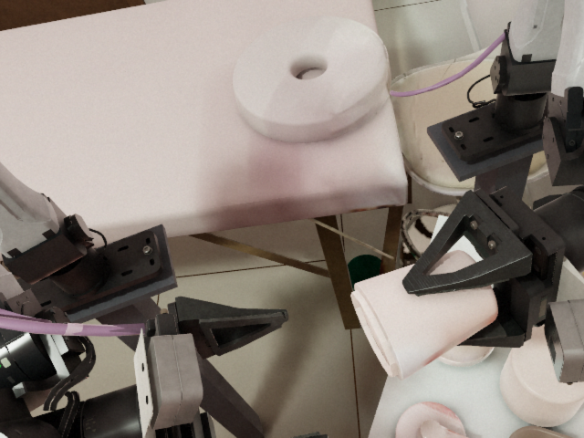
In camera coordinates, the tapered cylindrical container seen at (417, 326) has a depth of 36.9 centimeters.
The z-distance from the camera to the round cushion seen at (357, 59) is 103.9 centimeters.
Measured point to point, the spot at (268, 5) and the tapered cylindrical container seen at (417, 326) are 107.8 centimeters apart.
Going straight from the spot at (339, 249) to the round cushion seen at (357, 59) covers 41.2 centimeters.
